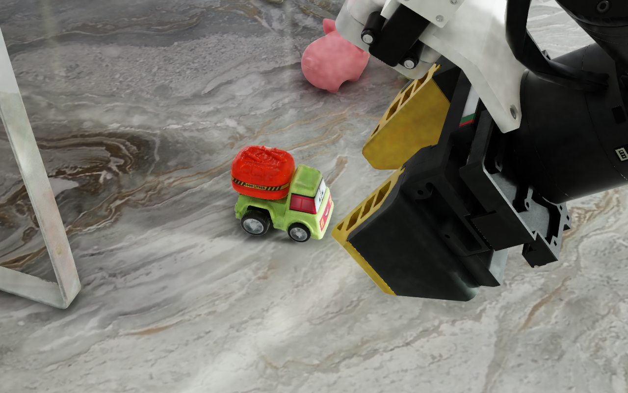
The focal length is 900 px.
Seen from the camera, the plastic toy @ (268,183) lies at a depth of 17 inches.
The surface at (442,293) appears at a camera distance of 15 inches.
In the depth comparison of the surface at (174,383) and the surface at (43,38), the closer one is the surface at (174,383).
The range from the camera to the surface at (214,271) is 17 inches.
In camera coordinates, the surface at (299,300) has a depth of 16 inches.
Looking at the surface at (65,151) and the surface at (442,123), the camera sits closer to the surface at (442,123).
The distance of the surface at (214,271) from the plastic toy @ (268,183) is about 2 inches.
